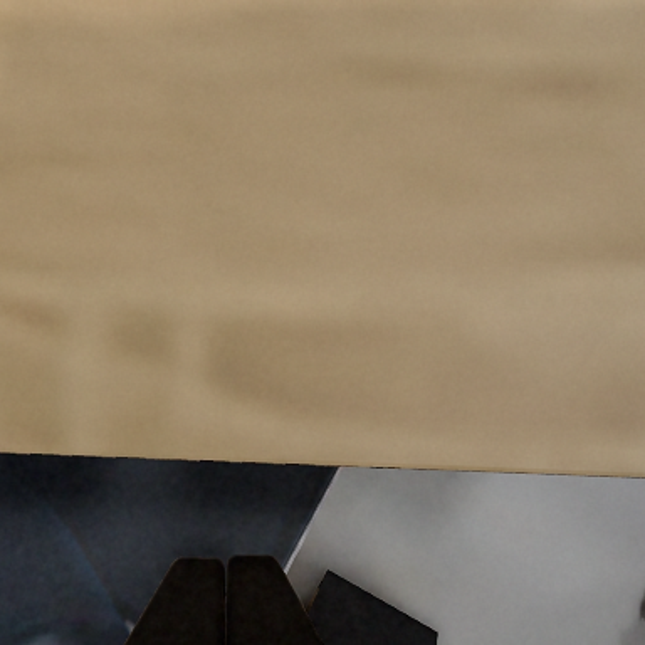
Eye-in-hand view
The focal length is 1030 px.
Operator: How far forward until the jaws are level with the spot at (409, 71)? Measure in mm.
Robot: Approx. 5 millimeters.
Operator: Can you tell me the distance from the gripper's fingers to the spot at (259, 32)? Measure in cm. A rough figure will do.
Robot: Around 5 centimeters, I'd say.
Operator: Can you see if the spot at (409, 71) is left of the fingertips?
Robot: no
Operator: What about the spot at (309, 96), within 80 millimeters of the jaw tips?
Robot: yes
